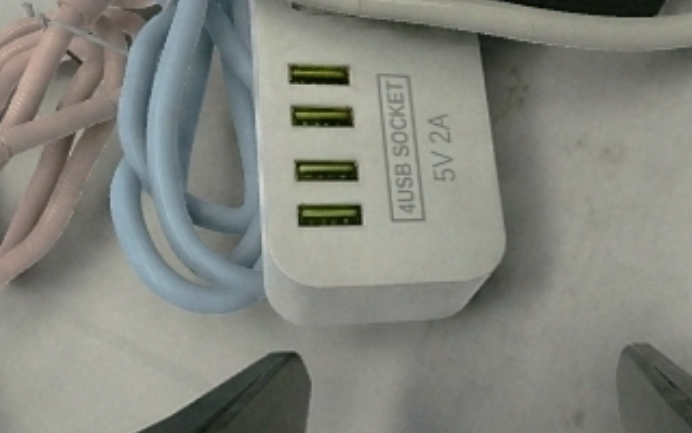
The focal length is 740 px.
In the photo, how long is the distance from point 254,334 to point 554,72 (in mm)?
109

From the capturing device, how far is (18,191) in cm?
28.4

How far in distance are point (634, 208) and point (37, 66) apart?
0.17 metres

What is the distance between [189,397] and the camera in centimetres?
22.0

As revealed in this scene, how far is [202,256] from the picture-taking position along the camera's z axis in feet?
0.61

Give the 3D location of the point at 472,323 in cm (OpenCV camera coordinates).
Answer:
(3.2, 2.7, 17.8)

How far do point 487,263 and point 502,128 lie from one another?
51 mm

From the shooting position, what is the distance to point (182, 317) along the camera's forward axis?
0.23 meters

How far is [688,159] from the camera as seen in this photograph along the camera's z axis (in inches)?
6.32

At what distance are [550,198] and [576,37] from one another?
0.134 ft

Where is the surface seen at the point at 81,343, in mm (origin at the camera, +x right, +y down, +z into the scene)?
(-81, 41, 248)

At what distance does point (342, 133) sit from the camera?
158 mm

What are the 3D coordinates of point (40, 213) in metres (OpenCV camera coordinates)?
(-0.089, 0.000, 0.244)

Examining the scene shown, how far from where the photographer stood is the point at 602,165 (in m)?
0.17

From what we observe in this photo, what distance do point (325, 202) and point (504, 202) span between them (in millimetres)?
54

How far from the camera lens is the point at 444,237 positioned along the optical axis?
5.96 inches

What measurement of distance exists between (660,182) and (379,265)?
7.0 cm

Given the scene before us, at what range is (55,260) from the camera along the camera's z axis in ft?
0.87
